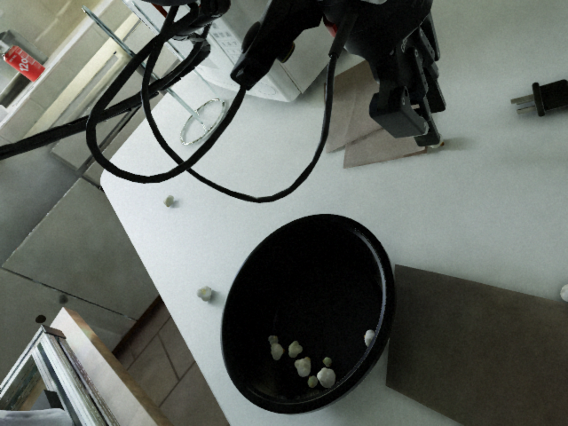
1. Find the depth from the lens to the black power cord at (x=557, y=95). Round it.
33 centimetres.
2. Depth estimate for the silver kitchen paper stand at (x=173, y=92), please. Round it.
75 centimetres.
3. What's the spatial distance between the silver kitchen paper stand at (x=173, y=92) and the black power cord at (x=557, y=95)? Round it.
65 centimetres.
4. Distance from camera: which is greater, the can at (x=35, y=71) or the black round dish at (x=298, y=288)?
The can.
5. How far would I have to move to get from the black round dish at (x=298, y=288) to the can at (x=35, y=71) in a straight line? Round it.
134 centimetres.
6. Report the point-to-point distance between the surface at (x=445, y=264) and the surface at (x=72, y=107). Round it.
134 centimetres.
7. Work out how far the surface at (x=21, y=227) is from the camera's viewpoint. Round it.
134 centimetres.
